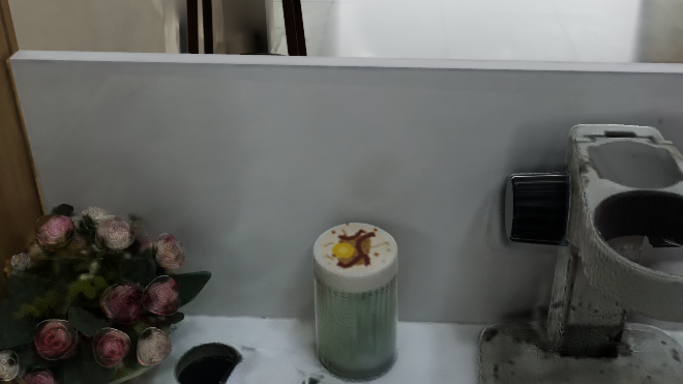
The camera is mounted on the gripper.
> need width of the green jar at x=345, y=296
0.064 m
> Could you tell me how long the green jar at x=345, y=296 is in the real world?
0.124 m
> Find the distance between the green jar at x=345, y=296 and the camera.
0.591 m
> Need depth of the pink artificial flowers at x=67, y=323 from the camera.
0.559 m
